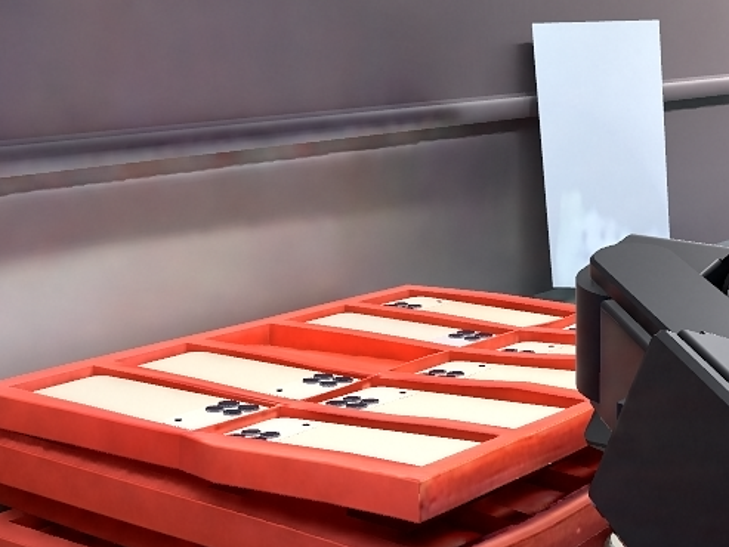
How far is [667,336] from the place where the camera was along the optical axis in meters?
0.668

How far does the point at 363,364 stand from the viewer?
1302 millimetres

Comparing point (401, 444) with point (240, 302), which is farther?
point (240, 302)

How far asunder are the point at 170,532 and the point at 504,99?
0.872 metres

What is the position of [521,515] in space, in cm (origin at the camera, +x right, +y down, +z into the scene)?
(9.8, 15.1, 104.0)

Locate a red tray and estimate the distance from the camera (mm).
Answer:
(71,426), 1098 mm

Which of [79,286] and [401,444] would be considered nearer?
[401,444]

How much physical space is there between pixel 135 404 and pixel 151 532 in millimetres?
93

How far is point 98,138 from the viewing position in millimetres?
1297

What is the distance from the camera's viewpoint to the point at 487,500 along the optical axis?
1.102 meters

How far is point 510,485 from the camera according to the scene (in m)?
1.090

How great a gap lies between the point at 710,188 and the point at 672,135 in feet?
0.523

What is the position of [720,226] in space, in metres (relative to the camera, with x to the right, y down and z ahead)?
(0.500, -0.065, 2.353)

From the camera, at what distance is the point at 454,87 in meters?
1.740

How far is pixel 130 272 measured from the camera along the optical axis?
1369 millimetres

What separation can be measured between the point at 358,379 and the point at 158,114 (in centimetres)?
31.1

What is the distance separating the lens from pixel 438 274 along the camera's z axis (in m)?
1.762

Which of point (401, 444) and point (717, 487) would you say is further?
point (401, 444)
